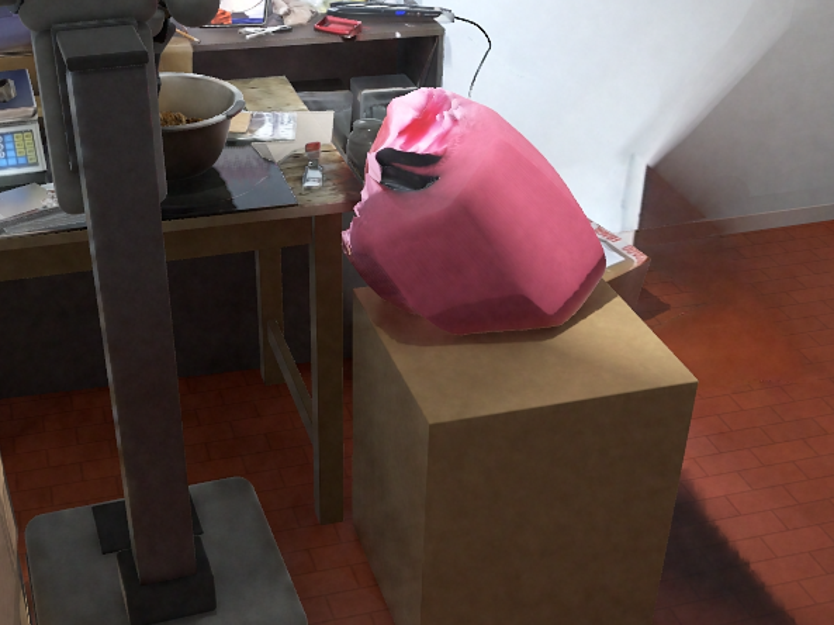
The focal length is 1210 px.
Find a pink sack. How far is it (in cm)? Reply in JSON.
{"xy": [480, 244], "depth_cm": 209.7}
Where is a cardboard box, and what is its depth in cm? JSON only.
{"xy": [505, 472], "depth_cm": 209.3}
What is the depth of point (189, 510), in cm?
208.0
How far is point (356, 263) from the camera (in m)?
2.237
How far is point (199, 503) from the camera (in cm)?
246.3
